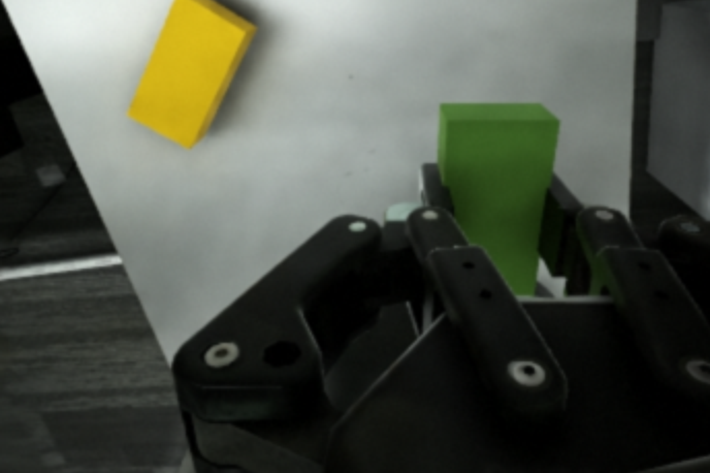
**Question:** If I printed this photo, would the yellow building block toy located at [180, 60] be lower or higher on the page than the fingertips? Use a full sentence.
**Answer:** In the photo, the yellow building block toy located at [180, 60] appears higher than the fingertips.

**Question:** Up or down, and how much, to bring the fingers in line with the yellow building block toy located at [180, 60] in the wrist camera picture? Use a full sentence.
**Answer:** Measured in the wrist cam image, the yellow building block toy located at [180, 60]'s vertical distance from the end effector's aim line is 3.1 cm up.

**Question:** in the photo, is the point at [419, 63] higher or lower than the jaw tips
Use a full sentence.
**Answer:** The point at [419, 63] is higher in the photo.

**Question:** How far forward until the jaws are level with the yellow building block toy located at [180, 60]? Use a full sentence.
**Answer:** The axial distance from the jaws to the yellow building block toy located at [180, 60] is 7.0 cm.

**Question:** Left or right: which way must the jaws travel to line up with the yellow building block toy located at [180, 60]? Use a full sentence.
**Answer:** In this image, the yellow building block toy located at [180, 60] sits on the gripper's left.

